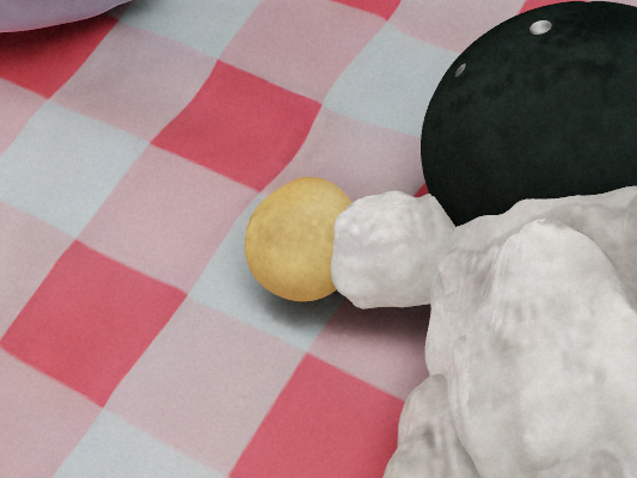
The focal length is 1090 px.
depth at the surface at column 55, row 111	36.1 centimetres
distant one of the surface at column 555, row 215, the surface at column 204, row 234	the surface at column 204, row 234
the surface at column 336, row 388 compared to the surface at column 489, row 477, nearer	the surface at column 489, row 477
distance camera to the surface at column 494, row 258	26.3 centimetres
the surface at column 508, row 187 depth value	26.6 centimetres
